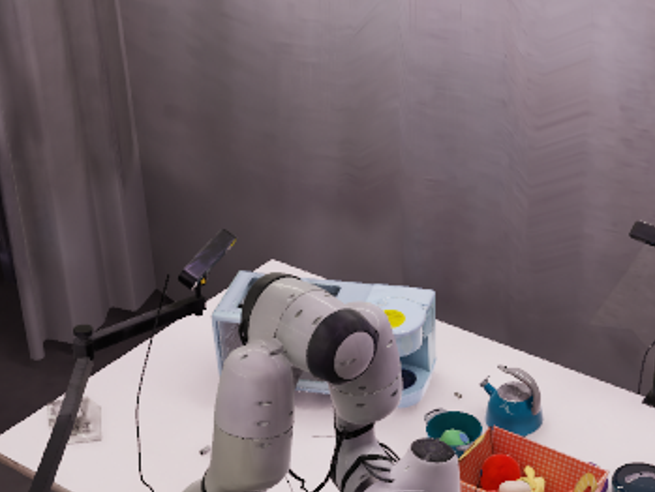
**Question:** what is distance of the blue kettle seen at (526,415) to the camera
Roughly is fine.
**Answer:** 9 ft

**Question:** How far off is the blue kettle seen at (526,415) from the spot at (252,162)? Roughly is fine.
**Answer:** 5 ft

**Question:** How far is the spot at (361,393) from where the picture was taken? Roughly is fine.
**Answer:** 6 ft

**Question:** Along the viewing direction, how far away is the spot at (252,162)? Roughly is fine.
**Answer:** 13 ft

**Question:** depth of the spot at (92,481)
Roughly is fine.
**Answer:** 9 ft

